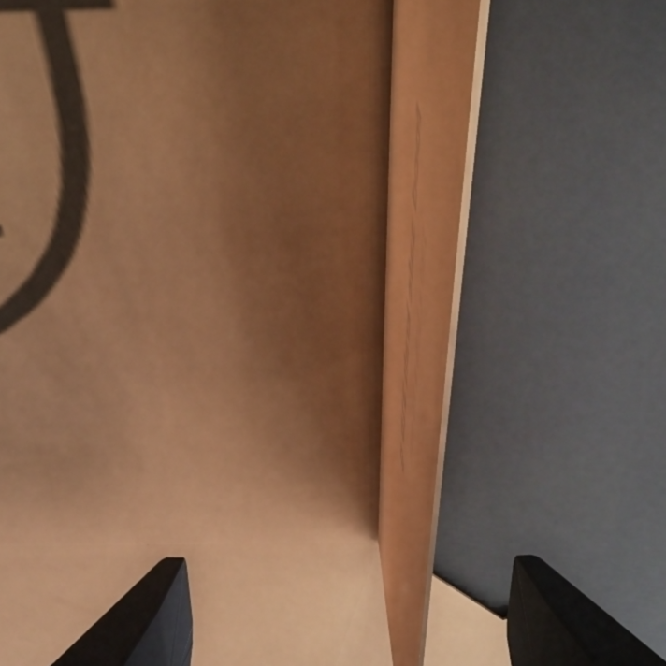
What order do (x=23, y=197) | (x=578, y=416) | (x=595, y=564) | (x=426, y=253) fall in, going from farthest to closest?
1. (x=595, y=564)
2. (x=578, y=416)
3. (x=23, y=197)
4. (x=426, y=253)

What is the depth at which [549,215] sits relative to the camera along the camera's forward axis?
0.09 meters

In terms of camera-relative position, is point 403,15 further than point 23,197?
No

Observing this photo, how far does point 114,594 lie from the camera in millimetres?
138

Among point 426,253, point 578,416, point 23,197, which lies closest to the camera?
point 426,253

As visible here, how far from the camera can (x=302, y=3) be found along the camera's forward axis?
76 mm

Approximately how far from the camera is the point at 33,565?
0.13 meters

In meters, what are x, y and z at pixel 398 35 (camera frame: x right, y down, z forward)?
(0.006, -0.026, 0.073)

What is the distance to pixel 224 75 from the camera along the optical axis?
0.264ft

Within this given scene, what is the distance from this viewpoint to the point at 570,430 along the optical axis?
115mm

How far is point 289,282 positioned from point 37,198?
29 mm

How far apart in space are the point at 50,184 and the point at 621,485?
8.9 cm

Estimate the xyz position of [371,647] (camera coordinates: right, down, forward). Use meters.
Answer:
(0.007, 0.057, 0.148)

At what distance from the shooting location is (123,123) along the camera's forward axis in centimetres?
8.4

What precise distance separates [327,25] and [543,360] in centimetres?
5.1

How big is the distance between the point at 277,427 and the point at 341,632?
0.174ft

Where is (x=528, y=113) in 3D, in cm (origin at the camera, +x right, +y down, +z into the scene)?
(2.0, -2.2, 8.5)

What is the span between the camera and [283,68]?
8.0 cm

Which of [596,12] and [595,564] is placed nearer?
[596,12]

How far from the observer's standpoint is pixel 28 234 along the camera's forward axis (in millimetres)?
92

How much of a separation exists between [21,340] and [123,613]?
0.04m

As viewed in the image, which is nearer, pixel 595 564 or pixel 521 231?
pixel 521 231
